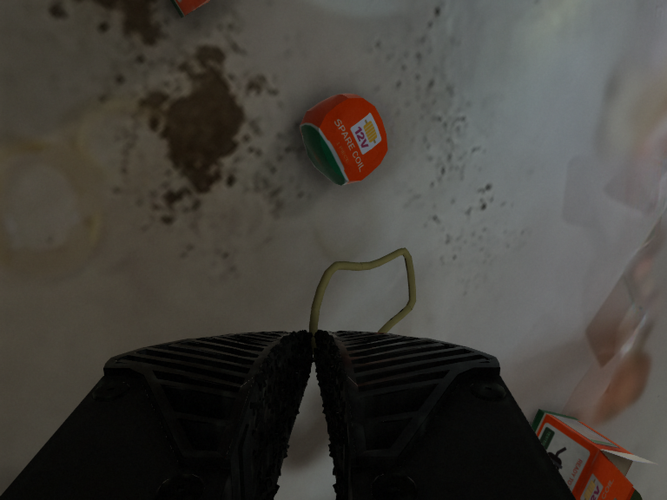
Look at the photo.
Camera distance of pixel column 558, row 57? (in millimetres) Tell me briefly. Estimated at 272mm.
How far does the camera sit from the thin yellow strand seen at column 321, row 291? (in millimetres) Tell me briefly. The thin yellow strand seen at column 321, row 291 sits about 119mm away.
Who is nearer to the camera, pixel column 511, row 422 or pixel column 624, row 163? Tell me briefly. Pixel column 511, row 422 is closer to the camera.
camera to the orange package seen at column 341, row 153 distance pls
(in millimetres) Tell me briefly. The camera is 196mm from the orange package seen at column 341, row 153.
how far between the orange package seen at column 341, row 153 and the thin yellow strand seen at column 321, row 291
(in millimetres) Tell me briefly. Around 92mm.
